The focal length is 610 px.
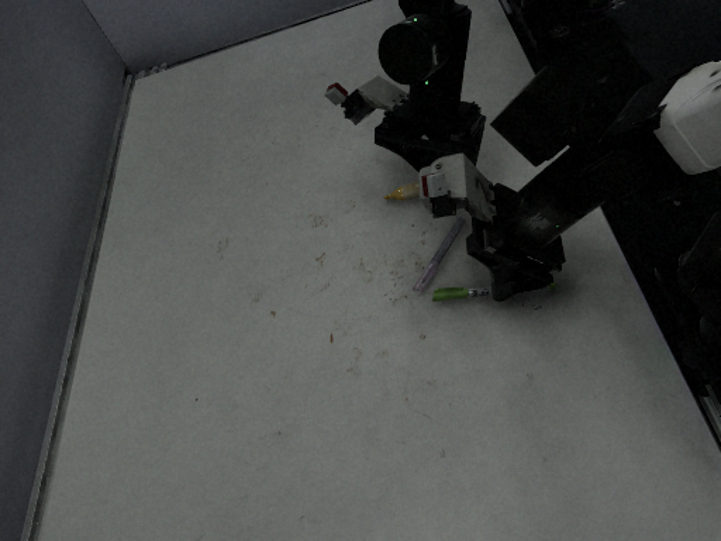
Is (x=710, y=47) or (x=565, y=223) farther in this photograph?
(x=710, y=47)

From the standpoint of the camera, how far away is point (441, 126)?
657mm

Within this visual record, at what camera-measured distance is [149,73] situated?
1.26 meters

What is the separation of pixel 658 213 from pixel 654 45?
1.030ft

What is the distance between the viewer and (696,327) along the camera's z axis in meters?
0.58

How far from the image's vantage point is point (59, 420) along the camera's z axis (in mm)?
799

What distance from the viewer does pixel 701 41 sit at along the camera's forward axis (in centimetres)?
85.4

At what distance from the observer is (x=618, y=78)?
85.3 cm

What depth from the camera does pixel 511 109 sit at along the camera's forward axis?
513mm

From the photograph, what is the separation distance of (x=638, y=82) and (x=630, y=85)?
1.1cm

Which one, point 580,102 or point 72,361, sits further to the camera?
point 72,361

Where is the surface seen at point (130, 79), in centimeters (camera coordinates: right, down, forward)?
(-47.8, -39.6, 127.2)

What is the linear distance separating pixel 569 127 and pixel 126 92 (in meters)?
1.02

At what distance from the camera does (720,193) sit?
699mm

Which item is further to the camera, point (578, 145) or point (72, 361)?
point (72, 361)

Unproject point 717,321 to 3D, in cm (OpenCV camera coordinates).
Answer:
(30.3, 4.4, 52.1)

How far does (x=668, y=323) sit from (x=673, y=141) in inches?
10.85
